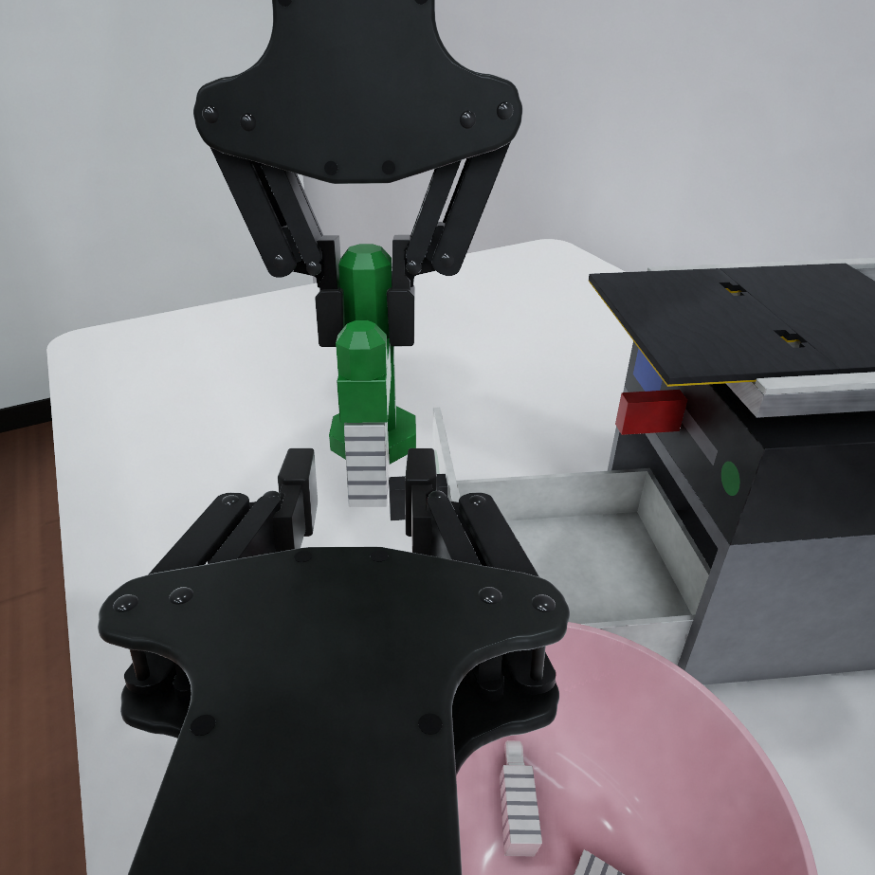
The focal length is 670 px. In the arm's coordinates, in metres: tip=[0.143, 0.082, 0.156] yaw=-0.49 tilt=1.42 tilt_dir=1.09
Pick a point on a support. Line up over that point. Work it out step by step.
Support: at (358, 466)
Spot straight below the gripper: (382, 786)
Error right in the picture ≈ -0.002 m
Error up in the picture ≈ 0.007 m
Picture right, in the arm's axes = (cos(yaw), sin(yaw)) = (cos(-0.49), sin(-0.49)) = (0.882, -0.471)
Picture up, in the arm's axes = (-sin(yaw), cos(yaw)) = (0.471, 0.882)
Move = error right · picture right + error up · picture up = -0.002 · (0.882, -0.471) + 0.007 · (0.471, 0.882) = (0.002, 0.007) m
Target = tip + move = (0.143, 0.082) + (0.002, 0.007) = (0.145, 0.089) m
Length of the move = √(0.002² + 0.007²) = 0.007 m
Lined up to begin with (within 0.02 m)? 0.007 < 0.02, so yes
